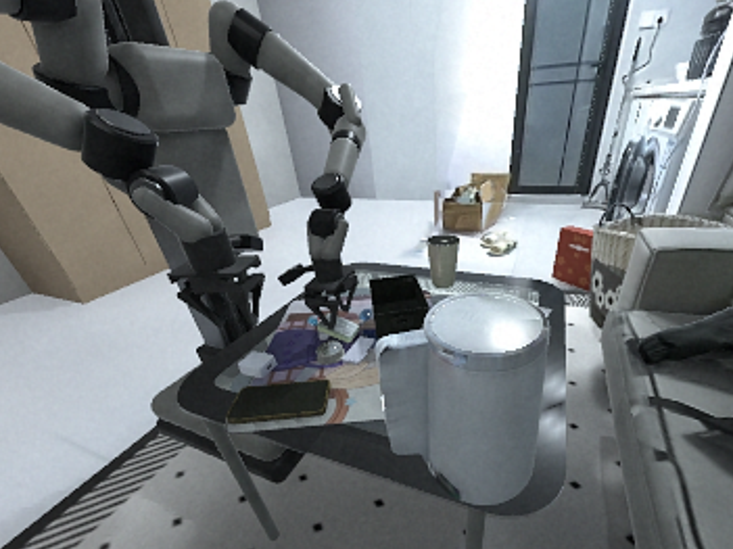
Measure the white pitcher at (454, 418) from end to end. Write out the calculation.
True size ≈ 25.2 cm
Opposite edges: (446, 492), (468, 292)
Size in the image = sqrt((468 - 446)^2 + (492 - 292)^2) = 201 px
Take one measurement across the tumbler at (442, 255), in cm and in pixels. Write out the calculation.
True size ≈ 14.8 cm
Opposite edges: (442, 234), (442, 288)
Size in the image = 288 - 234 = 54 px
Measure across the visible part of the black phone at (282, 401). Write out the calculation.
True size ≈ 16.3 cm
Opposite edges: (232, 406), (329, 397)
Size in the image = sqrt((329 - 232)^2 + (406 - 397)^2) = 97 px
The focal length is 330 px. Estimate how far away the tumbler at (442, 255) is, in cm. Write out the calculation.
Distance from the camera = focal length * true size / size in the image = 330 * 14.8 / 54 = 90.4 cm
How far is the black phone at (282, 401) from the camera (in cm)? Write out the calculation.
Distance from the camera = focal length * true size / size in the image = 330 * 16.3 / 97 = 55.5 cm
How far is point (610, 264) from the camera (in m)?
1.303
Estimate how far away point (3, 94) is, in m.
0.326
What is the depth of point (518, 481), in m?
0.400
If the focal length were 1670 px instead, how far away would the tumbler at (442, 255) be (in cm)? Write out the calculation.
Distance from the camera = focal length * true size / size in the image = 1670 * 14.8 / 54 = 457.7 cm
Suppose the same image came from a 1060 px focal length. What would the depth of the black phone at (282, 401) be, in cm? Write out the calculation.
Distance from the camera = focal length * true size / size in the image = 1060 * 16.3 / 97 = 178.1 cm
